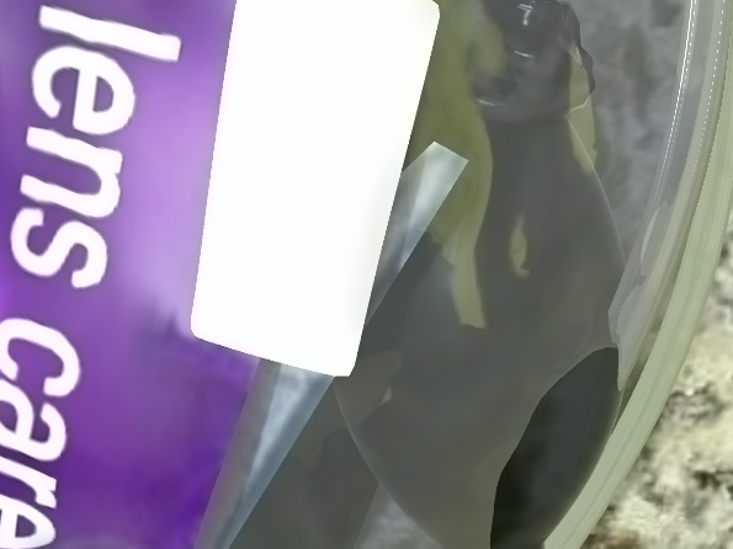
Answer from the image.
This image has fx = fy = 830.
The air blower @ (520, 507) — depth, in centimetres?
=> Around 12.8 centimetres.
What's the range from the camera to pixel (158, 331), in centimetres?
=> About 11.6 centimetres.
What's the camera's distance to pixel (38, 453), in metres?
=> Around 0.125 metres.
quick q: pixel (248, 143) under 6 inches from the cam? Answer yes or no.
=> yes
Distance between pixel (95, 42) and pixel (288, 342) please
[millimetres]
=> About 46 millimetres, straight-line.
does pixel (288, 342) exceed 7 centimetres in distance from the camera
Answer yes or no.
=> yes
